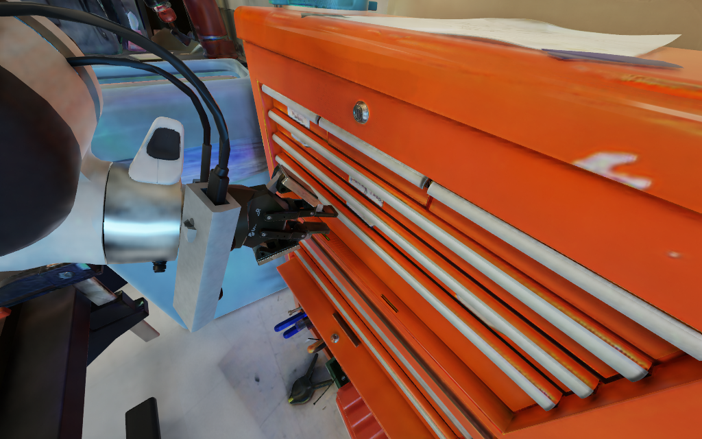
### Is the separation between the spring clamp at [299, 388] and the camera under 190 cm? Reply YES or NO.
YES

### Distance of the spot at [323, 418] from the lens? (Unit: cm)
77.6 cm

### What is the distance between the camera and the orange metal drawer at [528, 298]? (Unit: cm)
18.4 cm

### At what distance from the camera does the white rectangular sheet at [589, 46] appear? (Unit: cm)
15.5 cm

